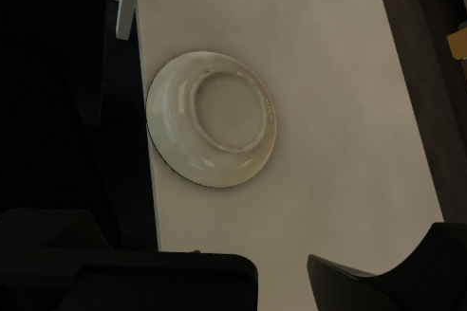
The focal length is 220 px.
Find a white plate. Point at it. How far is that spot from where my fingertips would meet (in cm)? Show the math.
Where the fingertips would meet: at (254, 258), depth ≈ 14.6 cm
White plate: at (217, 93), depth ≈ 25.9 cm
Ahead = object depth − fingertip depth = 25.9 − 14.6 = 11.3 cm
Right of the fingertips ≈ -4.2 cm
Down from the fingertips ≈ -13.0 cm
Total distance = √(ahead² + right² + down²) = √(11.3² + (-4.2)² + (-13.0)²) = 17.7 cm
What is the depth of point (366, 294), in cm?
7.5
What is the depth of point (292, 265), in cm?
30.6
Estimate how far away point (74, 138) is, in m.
0.360
